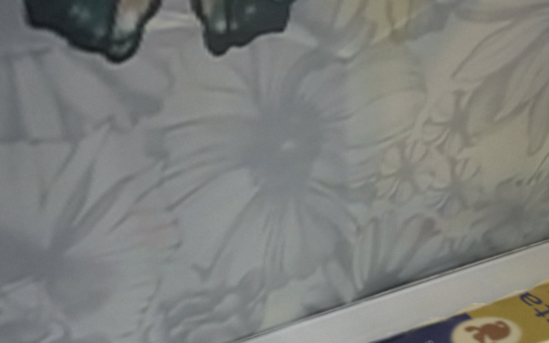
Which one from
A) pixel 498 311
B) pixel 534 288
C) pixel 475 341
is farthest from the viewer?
pixel 534 288

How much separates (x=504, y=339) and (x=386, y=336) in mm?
90

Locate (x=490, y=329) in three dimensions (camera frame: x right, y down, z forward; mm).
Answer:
(172, 125, 430)

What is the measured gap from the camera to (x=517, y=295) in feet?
1.51

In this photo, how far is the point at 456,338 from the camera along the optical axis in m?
0.42

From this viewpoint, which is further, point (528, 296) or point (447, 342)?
point (528, 296)

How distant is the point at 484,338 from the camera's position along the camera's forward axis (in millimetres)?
423

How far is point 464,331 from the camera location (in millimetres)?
431

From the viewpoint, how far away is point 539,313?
0.44m

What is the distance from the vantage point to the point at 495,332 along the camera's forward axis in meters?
0.43

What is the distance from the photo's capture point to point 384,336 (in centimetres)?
43.6

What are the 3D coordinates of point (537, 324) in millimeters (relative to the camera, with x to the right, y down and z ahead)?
(208, 121, 430)

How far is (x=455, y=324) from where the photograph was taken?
0.44 m

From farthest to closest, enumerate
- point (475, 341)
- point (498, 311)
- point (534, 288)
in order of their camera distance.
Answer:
1. point (534, 288)
2. point (498, 311)
3. point (475, 341)

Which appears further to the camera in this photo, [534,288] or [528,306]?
[534,288]

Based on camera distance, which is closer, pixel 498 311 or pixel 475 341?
pixel 475 341

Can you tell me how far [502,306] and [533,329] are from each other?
1.26 inches

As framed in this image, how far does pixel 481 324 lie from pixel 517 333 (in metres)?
0.03

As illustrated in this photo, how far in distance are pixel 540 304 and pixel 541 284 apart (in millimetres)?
34

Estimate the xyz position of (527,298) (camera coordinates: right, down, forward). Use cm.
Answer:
(21.2, 10.7, 45.5)

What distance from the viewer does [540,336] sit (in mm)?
420
